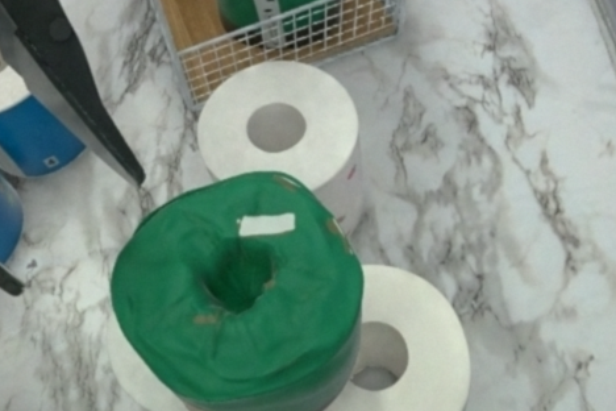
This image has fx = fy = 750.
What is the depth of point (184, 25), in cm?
68.4
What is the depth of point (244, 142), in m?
0.506
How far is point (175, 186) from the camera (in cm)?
63.2
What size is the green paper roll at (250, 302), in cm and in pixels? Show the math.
Physical span ≈ 13.2 cm
Opposite edges: (163, 205), (335, 398)
Span in pixels = √((335 - 163)² + (398 - 205)²) = 259 px
